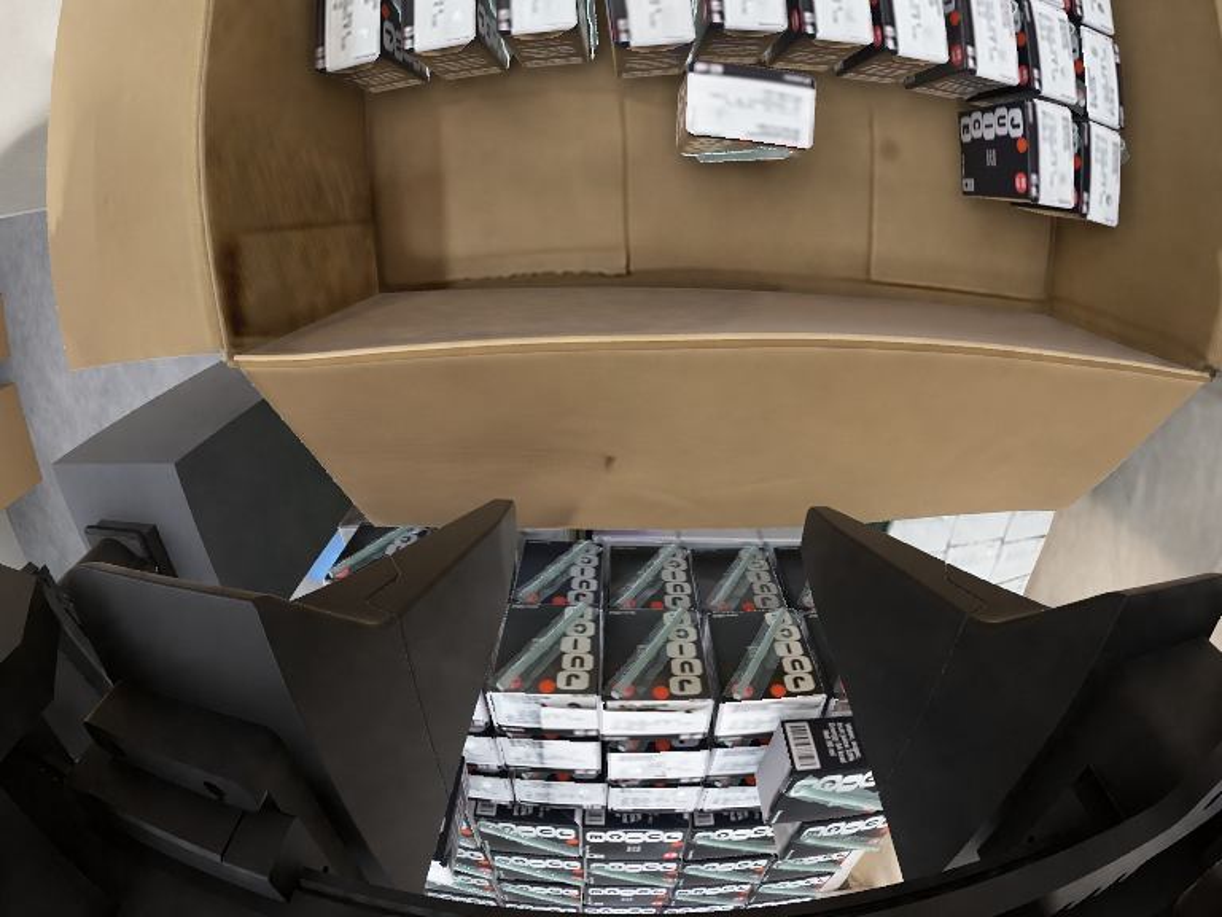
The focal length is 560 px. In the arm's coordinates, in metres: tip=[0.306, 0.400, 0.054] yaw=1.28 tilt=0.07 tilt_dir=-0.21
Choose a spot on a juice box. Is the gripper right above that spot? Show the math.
Juice box: pixel (1092, 206)
Spot straight below the gripper: (646, 405)
Error right in the picture ≈ 0.216 m
Error up in the picture ≈ 0.097 m
Picture right, in the arm's axes = (cos(yaw), sin(yaw)) = (cos(1.28), sin(1.28)) = (0.287, 0.958)
Picture up, in the arm's axes = (-sin(yaw), cos(yaw)) = (-0.958, 0.287)
Move = error right × picture right + error up × picture up = 0.216 × (0.287, 0.958) + 0.097 × (-0.958, 0.287) = (-0.031, 0.235) m
Goal = tip + move = (0.306, 0.400) + (-0.031, 0.235) = (0.275, 0.635) m
Distance to move = √((-0.031)² + 0.235²) = 0.237 m
Lined up (within 0.02 m)? 0.237 ≥ 0.02, so no
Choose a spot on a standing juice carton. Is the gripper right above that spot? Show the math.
Standing juice carton: pixel (548, 659)
Spot straight below the gripper: (646, 405)
Error right in the picture ≈ -0.036 m
Error up in the picture ≈ -0.123 m
Picture right, in the arm's axes = (cos(yaw), sin(yaw)) = (cos(1.28), sin(1.28)) = (0.287, 0.958)
Picture up, in the arm's axes = (-sin(yaw), cos(yaw)) = (-0.958, 0.287)
Move = error right × picture right + error up × picture up = -0.036 × (0.287, 0.958) + (-0.123) × (-0.958, 0.287) = (0.108, -0.070) m
Goal = tip + move = (0.306, 0.400) + (0.108, -0.070) = (0.414, 0.330) m
Distance to move = √(0.108² + (-0.070)²) = 0.129 m
Lined up (within 0.02 m)? 0.129 ≥ 0.02, so no
